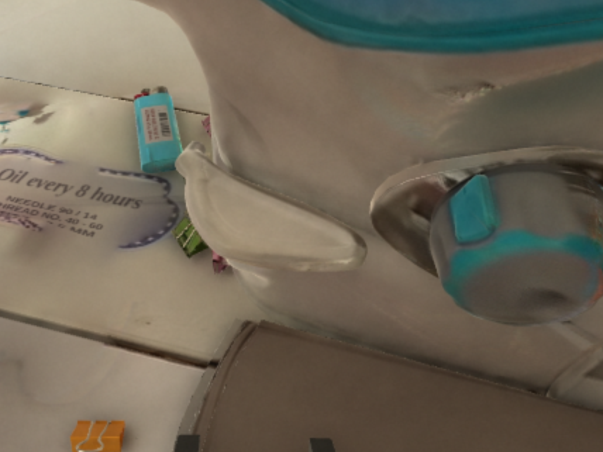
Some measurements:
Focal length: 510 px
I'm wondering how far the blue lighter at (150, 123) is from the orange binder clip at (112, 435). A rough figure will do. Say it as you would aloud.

nineteen centimetres

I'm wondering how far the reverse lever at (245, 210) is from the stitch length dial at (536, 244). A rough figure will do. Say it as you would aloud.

eight centimetres

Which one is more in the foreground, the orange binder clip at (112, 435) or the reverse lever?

the reverse lever

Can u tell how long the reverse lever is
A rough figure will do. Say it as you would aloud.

six centimetres

